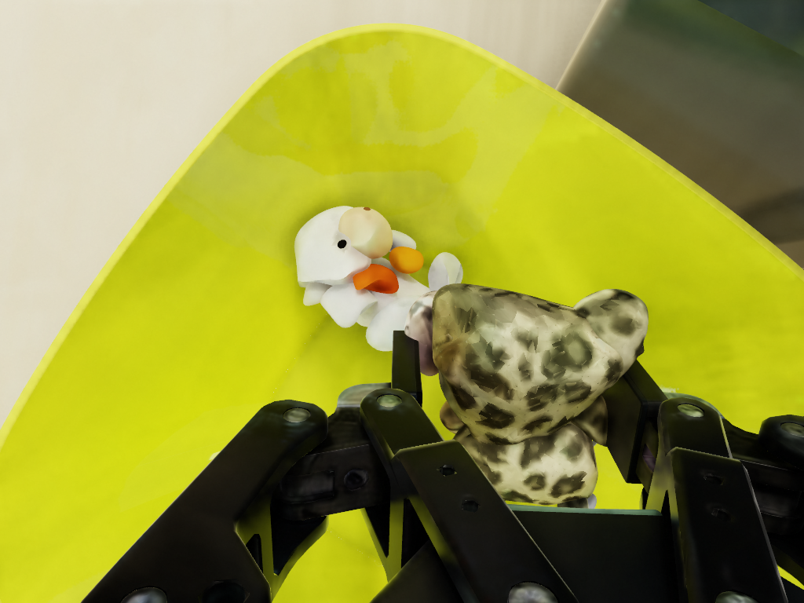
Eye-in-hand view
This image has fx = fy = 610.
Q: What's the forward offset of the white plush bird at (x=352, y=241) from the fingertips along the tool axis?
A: Around 27mm forward.
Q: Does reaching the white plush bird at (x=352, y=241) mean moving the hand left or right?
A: Pretty sure it's left.
